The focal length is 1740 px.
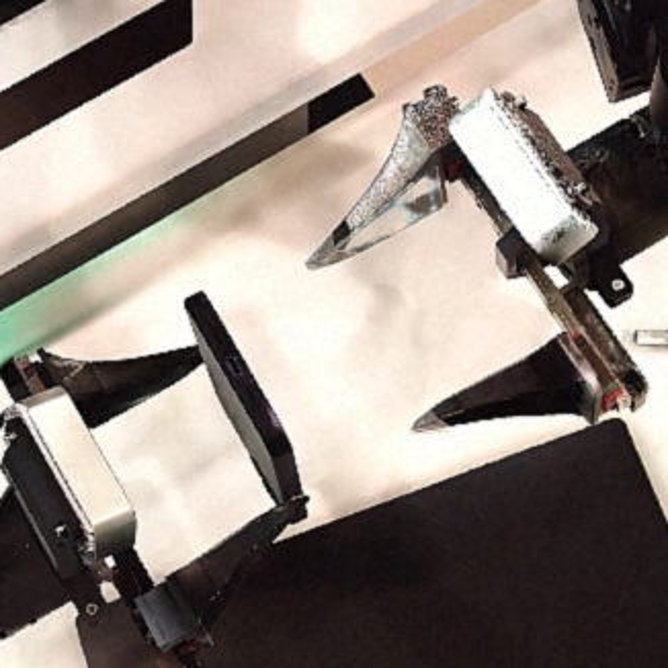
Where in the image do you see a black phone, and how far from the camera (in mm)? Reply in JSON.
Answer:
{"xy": [259, 427], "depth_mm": 713}

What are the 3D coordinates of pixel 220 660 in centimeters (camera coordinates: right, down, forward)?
(-6.1, 17.5, 93.4)

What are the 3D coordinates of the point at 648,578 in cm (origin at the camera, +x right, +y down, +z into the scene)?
(16.6, 12.9, 92.5)

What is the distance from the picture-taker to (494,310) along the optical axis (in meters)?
1.000

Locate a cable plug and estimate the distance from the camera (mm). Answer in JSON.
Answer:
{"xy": [642, 339], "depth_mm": 977}

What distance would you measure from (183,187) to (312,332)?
1.319 feet

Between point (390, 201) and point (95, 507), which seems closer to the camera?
point (95, 507)

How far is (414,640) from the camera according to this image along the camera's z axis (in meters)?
0.927

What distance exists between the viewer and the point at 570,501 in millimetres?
943

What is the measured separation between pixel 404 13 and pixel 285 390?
0.226 m

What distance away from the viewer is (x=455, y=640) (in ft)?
3.034

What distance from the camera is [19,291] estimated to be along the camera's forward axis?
1.385 m

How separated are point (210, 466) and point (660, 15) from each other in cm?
37.0

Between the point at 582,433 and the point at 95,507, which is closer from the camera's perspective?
the point at 95,507

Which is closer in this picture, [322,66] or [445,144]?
[445,144]

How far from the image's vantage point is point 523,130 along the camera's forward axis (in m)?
0.693

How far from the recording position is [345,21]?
3.240 ft

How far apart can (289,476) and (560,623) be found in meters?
0.231

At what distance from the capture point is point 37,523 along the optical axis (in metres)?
0.733
